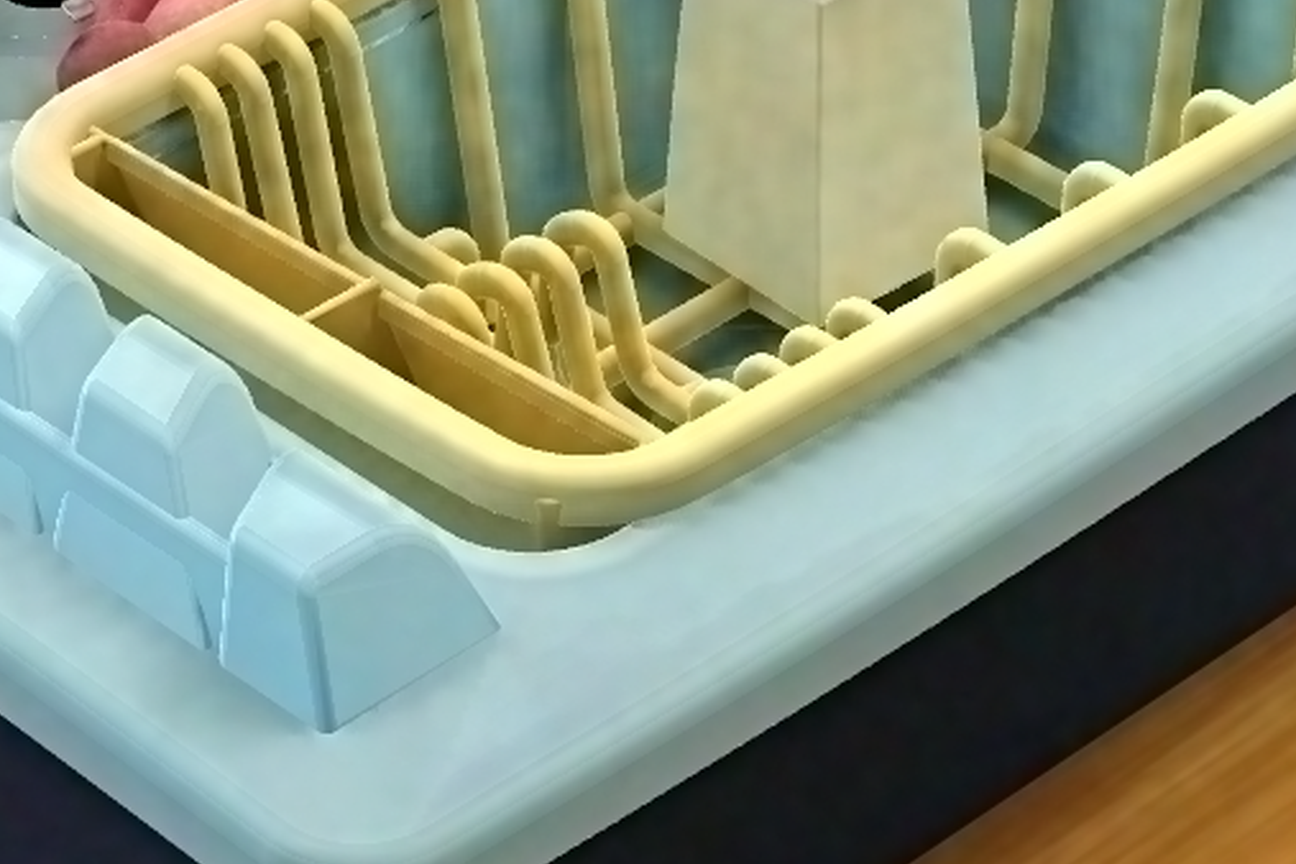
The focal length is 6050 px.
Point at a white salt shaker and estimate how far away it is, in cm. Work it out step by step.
Position in the image: (786, 172)
Opposite edges: (675, 65), (971, 39)
Apparent span = sqrt((971 - 675)^2 + (65 - 39)^2) = 297 px
Physical span ≈ 4.5 cm
Depth = focal length * physical span / apparent span = 6050 * 4.5 / 297 = 91.7 cm
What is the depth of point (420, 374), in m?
0.834
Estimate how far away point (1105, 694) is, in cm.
87.0
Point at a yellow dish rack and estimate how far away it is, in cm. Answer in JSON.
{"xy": [563, 484], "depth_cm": 78.4}
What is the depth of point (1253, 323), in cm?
82.3
